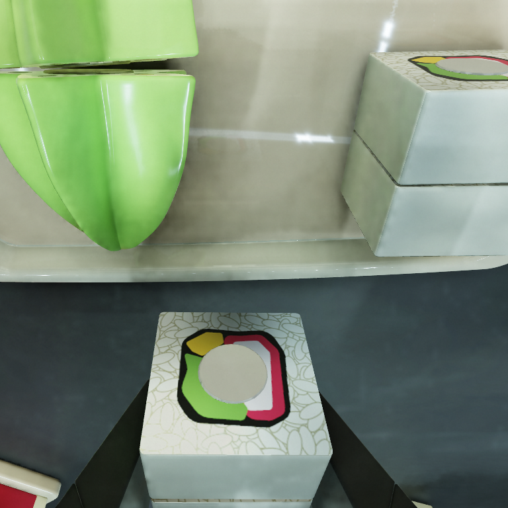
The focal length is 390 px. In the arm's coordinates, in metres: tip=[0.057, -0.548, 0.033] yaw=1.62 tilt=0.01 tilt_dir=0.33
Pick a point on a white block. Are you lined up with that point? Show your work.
White block: at (475, 141)
Where the gripper would land: (227, 280)
Error right in the picture ~ 0.051 m
Error up in the picture ~ 0.067 m
Picture right, in the arm's axes = (cos(yaw), sin(yaw)) = (cos(1.62), sin(1.62)) = (-0.049, 0.999)
Picture up, in the arm's axes = (-sin(yaw), cos(yaw)) = (-0.999, -0.049)
Move = error right * picture right + error up * picture up = 0.051 * (-0.049, 0.999) + 0.067 * (-0.999, -0.049) = (-0.069, 0.048) m
New position = tip + move = (0.057, -0.548) + (-0.069, 0.048) = (-0.012, -0.500) m
Length of the move = sqrt((-0.069)**2 + 0.048**2) = 0.084 m
Lined up (within 0.02 m)? 0.084 >= 0.02, so no
